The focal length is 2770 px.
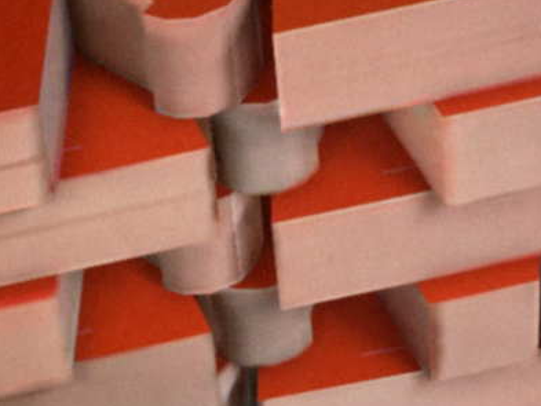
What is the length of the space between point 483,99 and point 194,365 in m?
0.142

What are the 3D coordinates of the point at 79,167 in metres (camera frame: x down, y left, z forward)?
(-0.011, 0.058, 0.838)

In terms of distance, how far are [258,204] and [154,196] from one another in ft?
0.216

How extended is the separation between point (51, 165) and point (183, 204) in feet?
0.172

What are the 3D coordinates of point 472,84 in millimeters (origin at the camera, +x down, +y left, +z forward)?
(-36, -61, 840)

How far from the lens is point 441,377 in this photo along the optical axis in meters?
0.930

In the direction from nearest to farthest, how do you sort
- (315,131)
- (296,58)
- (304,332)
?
(296,58) → (315,131) → (304,332)

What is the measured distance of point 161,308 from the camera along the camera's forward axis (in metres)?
0.909

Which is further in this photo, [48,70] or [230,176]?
[230,176]

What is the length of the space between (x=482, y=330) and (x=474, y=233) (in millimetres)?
39

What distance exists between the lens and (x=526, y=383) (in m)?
0.949

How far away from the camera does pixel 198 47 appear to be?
32.44 inches

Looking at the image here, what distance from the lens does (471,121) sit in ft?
2.760

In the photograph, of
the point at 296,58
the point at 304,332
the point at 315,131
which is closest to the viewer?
the point at 296,58

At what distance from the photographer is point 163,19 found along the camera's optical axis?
81.6 cm

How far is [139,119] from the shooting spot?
2.785 ft

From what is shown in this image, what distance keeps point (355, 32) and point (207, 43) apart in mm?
45

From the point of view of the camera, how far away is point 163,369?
0.910m

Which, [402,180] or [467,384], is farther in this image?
[467,384]

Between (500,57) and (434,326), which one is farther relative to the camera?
(434,326)

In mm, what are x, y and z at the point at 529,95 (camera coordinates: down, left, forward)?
(-32, -78, 840)

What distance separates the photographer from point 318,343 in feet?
3.105

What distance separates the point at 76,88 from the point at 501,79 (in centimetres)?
13.2
